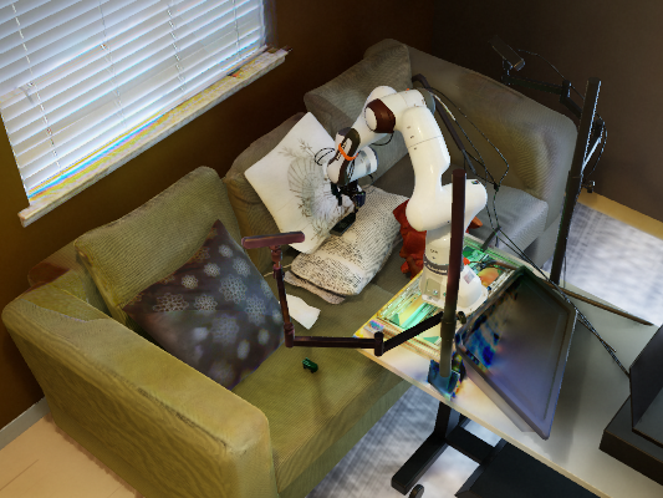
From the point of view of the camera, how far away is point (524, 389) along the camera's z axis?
8.186ft

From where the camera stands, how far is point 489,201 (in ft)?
12.51

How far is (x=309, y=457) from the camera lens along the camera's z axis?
9.902 ft

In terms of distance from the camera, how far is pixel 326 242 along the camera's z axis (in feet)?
11.31

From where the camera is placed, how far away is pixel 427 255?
112.51 inches

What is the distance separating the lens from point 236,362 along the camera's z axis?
3117 millimetres

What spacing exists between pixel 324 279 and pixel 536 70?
1.76 meters

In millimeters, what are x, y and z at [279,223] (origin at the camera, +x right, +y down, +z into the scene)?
(-187, -92, 3356)

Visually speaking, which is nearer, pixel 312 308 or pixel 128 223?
pixel 128 223

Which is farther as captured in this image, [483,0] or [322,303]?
[483,0]

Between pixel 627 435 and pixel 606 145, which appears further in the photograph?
pixel 606 145

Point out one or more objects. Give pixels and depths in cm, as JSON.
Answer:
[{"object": "white cloth", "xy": [311, 314], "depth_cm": 336.6}, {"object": "dark blue pillow", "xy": [222, 291], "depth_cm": 311.1}, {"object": "dark rectangular panel", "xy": [526, 315], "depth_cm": 269.2}]

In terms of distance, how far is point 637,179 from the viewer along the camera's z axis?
14.365ft

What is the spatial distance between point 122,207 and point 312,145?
0.75m

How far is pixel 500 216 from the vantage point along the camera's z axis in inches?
146.97

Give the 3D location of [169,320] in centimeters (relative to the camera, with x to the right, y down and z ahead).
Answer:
(-51.8, 22.9, 300.6)

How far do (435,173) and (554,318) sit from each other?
540 millimetres

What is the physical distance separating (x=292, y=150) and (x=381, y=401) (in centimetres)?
98.6
